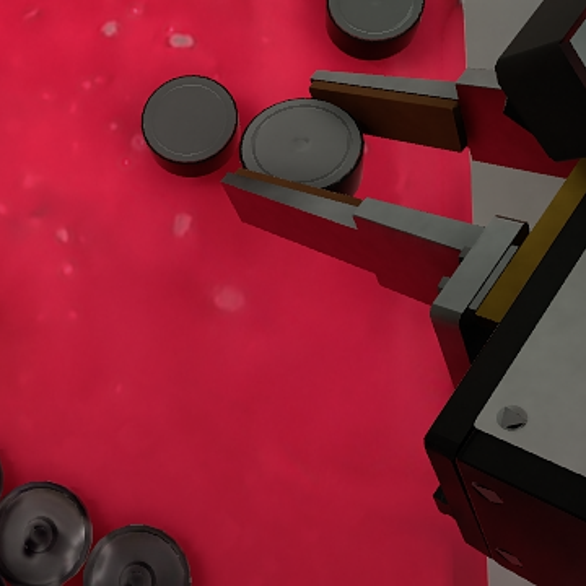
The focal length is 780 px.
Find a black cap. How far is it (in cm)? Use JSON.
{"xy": [191, 119], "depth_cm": 27.5}
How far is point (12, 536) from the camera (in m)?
0.257
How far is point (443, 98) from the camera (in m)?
0.196
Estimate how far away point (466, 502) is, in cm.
13.4
